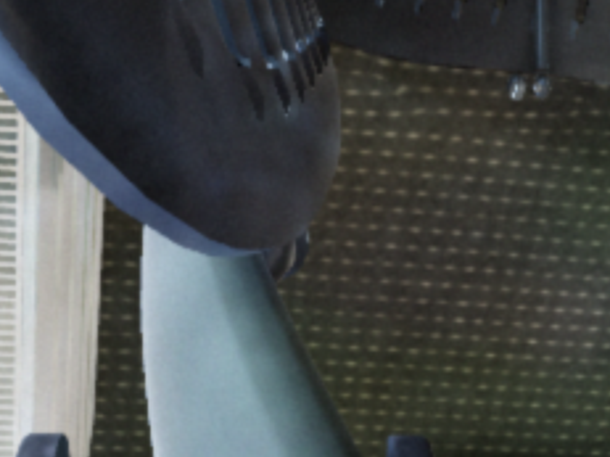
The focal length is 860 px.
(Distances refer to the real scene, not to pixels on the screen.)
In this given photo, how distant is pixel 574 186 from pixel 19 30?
3.425 ft

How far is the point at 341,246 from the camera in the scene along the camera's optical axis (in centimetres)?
107.3

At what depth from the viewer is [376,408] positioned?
1.178 meters

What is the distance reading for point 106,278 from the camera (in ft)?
3.441

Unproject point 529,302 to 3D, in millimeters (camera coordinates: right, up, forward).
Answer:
(289, -94, 1141)

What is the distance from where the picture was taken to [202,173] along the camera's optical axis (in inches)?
5.34

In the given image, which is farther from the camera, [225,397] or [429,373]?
[429,373]

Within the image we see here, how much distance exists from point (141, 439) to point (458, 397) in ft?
1.396

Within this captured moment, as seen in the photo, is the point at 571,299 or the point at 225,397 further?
the point at 571,299

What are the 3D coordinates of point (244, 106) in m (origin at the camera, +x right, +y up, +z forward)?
(-0.012, 0.024, 0.165)

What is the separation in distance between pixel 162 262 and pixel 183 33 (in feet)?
0.320

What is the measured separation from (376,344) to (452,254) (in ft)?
0.509

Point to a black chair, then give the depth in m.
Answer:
(67, 9), 0.105 m

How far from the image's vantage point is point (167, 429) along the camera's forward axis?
174 mm

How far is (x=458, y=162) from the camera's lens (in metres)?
1.041

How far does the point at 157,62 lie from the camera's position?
0.127 metres

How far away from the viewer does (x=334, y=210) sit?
105.1cm
